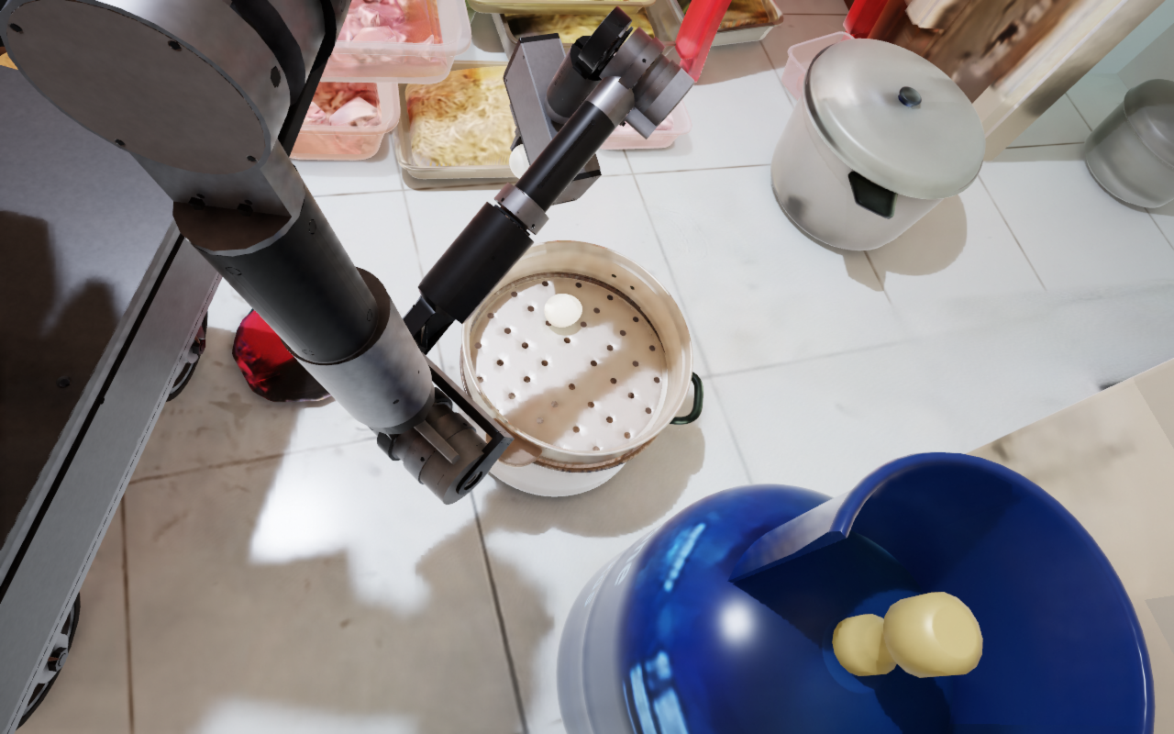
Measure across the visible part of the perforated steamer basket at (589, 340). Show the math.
Physical size ≈ 28.4 cm
Edge pixels: (463, 360), (691, 343)
Size in pixels = √((691 − 463)² + (360 − 343)²) = 229 px
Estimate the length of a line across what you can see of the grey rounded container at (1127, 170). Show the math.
Physical size ≈ 22.3 cm
Edge pixels: (1097, 124), (1160, 206)
Size in pixels = √((1160 − 1097)² + (206 − 124)²) = 103 px
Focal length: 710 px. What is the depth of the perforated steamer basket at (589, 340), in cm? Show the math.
Distance from the camera = focal length × physical size / size in pixels = 710 × 28.4 / 229 = 88.1 cm
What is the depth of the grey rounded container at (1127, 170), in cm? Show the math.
Distance from the camera = focal length × physical size / size in pixels = 710 × 22.3 / 103 = 153.7 cm
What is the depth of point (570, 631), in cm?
74.7
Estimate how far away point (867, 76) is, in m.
1.153
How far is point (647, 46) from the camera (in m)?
0.581
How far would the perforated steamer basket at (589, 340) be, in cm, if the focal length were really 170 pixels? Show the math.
Distance from the camera = focal length × physical size / size in pixels = 170 × 28.4 / 229 = 21.1 cm
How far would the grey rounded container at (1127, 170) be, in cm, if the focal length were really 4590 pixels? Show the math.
Distance from the camera = focal length × physical size / size in pixels = 4590 × 22.3 / 103 = 993.8 cm
